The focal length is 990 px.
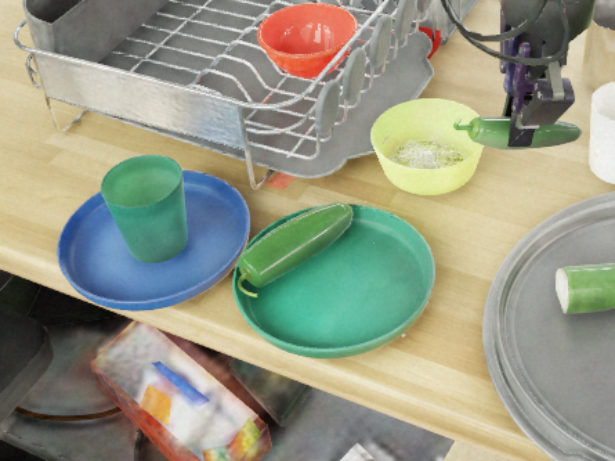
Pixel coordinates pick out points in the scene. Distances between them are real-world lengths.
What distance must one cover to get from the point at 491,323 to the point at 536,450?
12.1 centimetres

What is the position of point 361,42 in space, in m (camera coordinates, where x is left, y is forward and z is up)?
(-0.063, 1.148, 0.219)

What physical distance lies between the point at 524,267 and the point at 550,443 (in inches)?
7.83

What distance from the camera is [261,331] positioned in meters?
0.88

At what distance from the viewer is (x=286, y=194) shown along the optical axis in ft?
3.41

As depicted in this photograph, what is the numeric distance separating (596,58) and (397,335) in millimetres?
435

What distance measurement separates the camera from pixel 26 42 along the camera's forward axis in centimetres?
131.0

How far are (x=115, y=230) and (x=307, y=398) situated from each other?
0.67 m

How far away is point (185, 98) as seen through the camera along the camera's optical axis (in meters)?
1.00

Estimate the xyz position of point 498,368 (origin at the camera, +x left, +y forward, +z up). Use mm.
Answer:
(-160, 831, -115)

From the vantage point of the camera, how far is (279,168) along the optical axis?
1.03 meters

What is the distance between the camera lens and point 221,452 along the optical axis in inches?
58.05

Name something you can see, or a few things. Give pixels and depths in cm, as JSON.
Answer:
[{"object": "green plate", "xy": [366, 273], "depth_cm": 94.0}, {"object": "green cup", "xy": [158, 226], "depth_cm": 94.1}, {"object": "box", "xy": [227, 442], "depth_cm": 148.6}, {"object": "green cucumber", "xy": [481, 130], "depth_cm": 83.0}]

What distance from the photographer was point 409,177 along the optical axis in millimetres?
988

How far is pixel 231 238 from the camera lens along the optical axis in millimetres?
995
